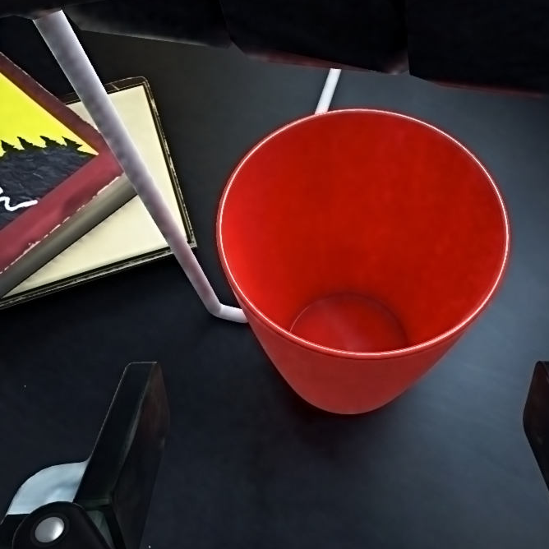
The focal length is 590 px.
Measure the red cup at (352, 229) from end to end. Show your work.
Actual size: about 7.8 cm
Edge pixels: (277, 129), (445, 354)
Size in pixels = sqrt((445 - 277)^2 + (354 - 129)^2) = 281 px
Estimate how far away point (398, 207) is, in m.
0.200
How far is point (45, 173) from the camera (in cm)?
24.5
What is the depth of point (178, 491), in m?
0.217
